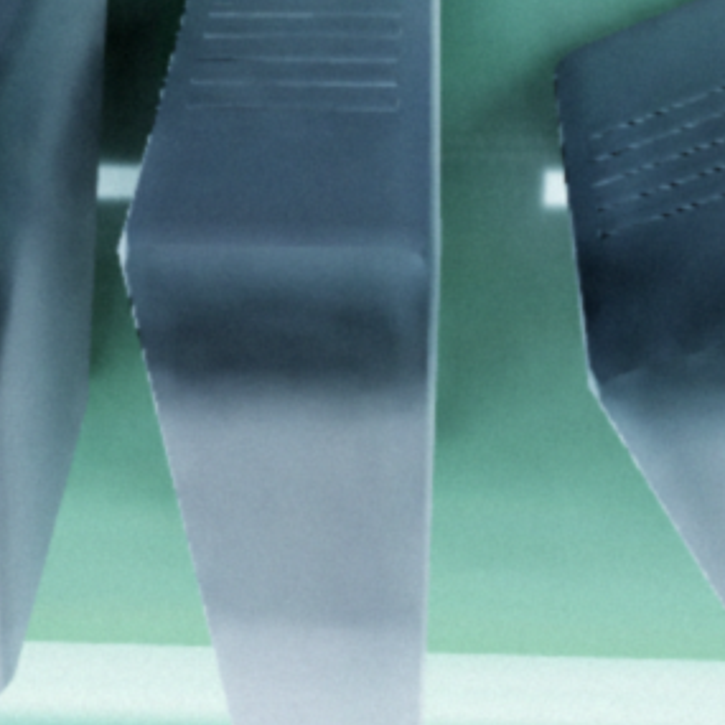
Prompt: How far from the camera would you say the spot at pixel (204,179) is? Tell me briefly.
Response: Roughly 10.2 centimeters from the viewpoint.

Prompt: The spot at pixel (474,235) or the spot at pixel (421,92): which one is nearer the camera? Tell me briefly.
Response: Closer: the spot at pixel (421,92)

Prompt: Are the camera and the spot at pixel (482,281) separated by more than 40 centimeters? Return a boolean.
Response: false

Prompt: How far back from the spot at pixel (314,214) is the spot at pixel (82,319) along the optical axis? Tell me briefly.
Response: The gap is 7.1 centimeters.

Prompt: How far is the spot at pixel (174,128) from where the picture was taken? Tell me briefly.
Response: It's roughly 10.7 centimeters from the lens.

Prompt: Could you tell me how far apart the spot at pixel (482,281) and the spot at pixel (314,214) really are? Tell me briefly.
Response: About 8.1 centimeters.

